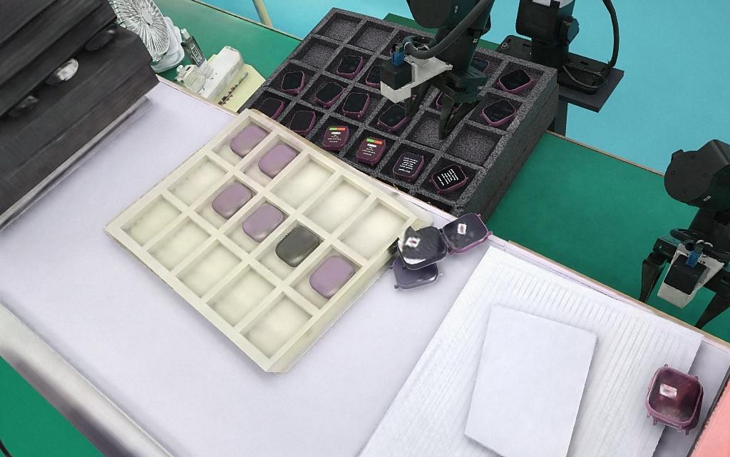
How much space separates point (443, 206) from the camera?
919mm

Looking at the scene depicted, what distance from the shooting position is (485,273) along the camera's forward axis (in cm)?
66.4

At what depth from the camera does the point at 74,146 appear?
83.5cm

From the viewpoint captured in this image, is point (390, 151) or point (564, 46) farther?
point (564, 46)

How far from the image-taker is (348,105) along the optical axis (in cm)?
105.2

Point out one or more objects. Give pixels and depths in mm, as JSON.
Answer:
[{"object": "white rectangular slab", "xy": [529, 390], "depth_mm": 582}, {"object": "purple watch", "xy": [666, 392], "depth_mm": 537}, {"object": "dark grey foam tray", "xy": [552, 98], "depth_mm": 1033}]

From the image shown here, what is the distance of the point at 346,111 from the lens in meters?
1.046

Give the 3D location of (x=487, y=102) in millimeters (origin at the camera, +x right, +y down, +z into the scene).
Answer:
(191, -195, 1011)

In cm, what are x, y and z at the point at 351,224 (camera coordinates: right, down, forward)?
(-1.5, -0.4, 72.3)

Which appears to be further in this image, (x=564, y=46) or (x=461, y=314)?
(x=564, y=46)

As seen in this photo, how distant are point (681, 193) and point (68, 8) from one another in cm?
72.7

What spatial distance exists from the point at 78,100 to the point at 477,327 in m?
0.554

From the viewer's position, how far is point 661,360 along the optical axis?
0.580 metres

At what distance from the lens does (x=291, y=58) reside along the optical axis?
1.141 meters

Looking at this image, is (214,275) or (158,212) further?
(158,212)

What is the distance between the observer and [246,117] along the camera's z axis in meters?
0.848

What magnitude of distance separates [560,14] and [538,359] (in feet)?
2.065

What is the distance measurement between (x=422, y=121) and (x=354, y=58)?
0.187 metres
